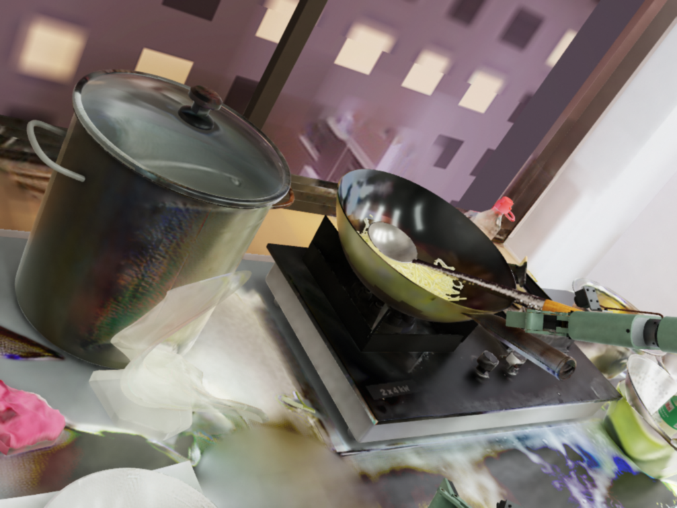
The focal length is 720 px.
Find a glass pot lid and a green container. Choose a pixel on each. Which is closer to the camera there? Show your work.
Glass pot lid: at (229, 150), depth ≈ 96.8 cm
Green container: at (617, 415), depth ≈ 159.6 cm
Compare the depths: 96.8 < 159.6
Closer: glass pot lid
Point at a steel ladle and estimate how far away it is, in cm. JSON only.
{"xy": [387, 245], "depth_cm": 135.4}
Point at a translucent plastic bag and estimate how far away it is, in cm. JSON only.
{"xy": [158, 409], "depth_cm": 99.1}
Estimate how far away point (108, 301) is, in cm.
96.6
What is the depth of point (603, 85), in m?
2.110
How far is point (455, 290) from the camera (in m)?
1.354
